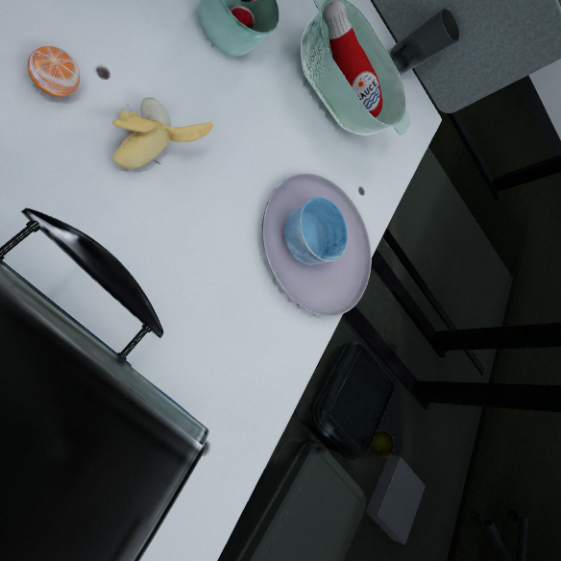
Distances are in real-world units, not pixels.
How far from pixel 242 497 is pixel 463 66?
1103mm

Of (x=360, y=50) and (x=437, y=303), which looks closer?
(x=360, y=50)

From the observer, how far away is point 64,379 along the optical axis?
295 millimetres

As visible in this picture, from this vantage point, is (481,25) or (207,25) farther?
(481,25)

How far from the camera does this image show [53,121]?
1.689 ft

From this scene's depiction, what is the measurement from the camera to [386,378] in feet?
4.884

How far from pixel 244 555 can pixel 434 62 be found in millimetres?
1375

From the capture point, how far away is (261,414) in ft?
2.093

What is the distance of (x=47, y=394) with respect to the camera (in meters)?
0.286

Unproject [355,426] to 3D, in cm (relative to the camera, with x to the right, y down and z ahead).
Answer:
(24.8, 48.4, 136.1)

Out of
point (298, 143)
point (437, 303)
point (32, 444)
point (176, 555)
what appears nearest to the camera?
point (32, 444)

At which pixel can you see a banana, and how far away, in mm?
[139,148], 539 mm

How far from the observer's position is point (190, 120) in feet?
2.114

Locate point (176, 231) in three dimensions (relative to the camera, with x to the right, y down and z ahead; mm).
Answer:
(-153, -72, 597)

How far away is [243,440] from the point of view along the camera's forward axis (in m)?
0.611

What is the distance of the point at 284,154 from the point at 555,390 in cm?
125.3

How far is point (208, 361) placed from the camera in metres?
0.596

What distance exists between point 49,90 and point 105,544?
493mm

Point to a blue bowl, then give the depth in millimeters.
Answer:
[324, 241], 775 millimeters
